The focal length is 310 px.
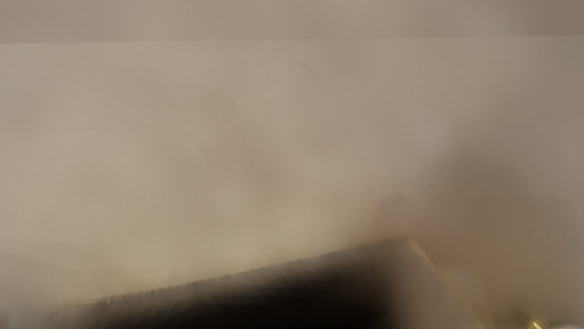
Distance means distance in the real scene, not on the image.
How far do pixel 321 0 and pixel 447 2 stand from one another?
382mm

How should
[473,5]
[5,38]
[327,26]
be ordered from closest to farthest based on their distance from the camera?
[5,38] → [327,26] → [473,5]

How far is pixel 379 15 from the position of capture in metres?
0.813

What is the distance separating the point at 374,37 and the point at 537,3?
1.995 feet

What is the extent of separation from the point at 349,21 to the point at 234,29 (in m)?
0.290

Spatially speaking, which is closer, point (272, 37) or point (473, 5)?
point (272, 37)

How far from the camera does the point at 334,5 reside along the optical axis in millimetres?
782

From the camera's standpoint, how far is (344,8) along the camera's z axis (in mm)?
788

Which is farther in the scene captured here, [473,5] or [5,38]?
[473,5]

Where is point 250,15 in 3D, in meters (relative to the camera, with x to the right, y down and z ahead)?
(-0.096, -0.342, 0.720)

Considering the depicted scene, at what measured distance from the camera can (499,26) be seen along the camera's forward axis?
3.016 ft

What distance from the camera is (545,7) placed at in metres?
0.980

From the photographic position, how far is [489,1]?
0.921m

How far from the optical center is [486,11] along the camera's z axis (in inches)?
35.96

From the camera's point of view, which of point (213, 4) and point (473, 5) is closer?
point (213, 4)

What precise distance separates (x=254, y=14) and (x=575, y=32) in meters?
1.037

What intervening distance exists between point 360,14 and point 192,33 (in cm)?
42.1

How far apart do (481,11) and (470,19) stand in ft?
0.173

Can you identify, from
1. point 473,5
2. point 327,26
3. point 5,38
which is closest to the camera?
point 5,38

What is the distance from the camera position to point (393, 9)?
0.827 metres

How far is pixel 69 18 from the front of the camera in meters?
0.619

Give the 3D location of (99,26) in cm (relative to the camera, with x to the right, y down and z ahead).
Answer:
(-39.0, -27.8, 63.2)

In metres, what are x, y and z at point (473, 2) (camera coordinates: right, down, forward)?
(0.524, -0.469, 0.904)
